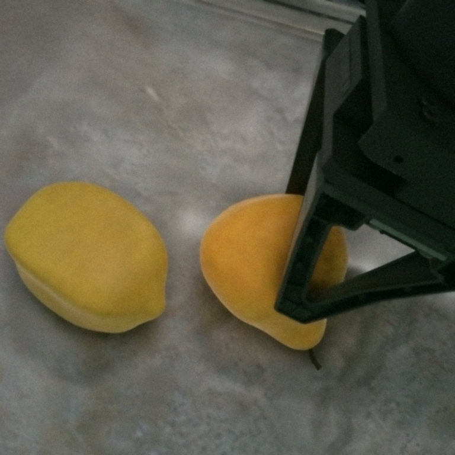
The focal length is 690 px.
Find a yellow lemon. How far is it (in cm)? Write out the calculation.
Location: (52, 247)
Edge pixels: (25, 203), (160, 314)
Apparent span = √((160 - 25)² + (314 - 203)²) = 175 px
Actual span ≈ 6.9 cm
Distance from the camera = focal length × actual span / apparent span = 690 × 6.9 / 175 = 27.2 cm
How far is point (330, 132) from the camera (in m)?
0.20
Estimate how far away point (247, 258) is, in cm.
25.3
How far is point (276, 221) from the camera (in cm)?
25.7
